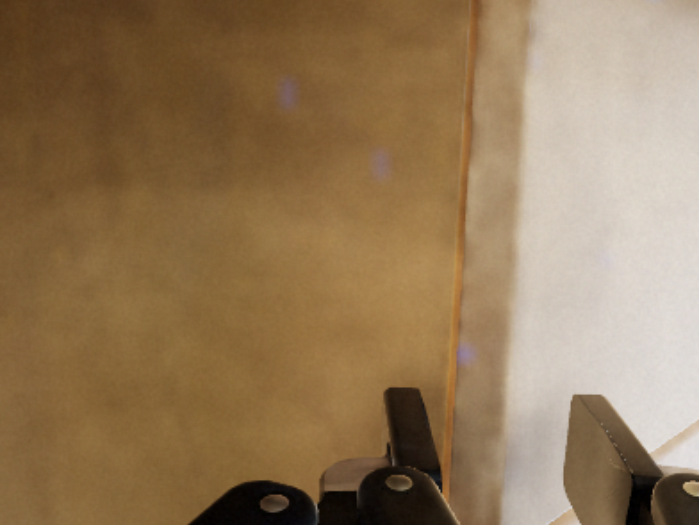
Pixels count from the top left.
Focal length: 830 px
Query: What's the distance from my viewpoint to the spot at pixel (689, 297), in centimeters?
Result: 24.2 cm
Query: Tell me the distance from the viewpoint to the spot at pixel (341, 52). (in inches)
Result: 7.2 in
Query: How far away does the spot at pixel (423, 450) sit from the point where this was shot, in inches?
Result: 5.4 in
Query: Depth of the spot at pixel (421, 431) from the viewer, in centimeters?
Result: 14.5 cm
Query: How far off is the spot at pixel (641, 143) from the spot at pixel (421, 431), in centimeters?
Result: 9.9 cm
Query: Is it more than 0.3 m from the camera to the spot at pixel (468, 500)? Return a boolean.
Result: false
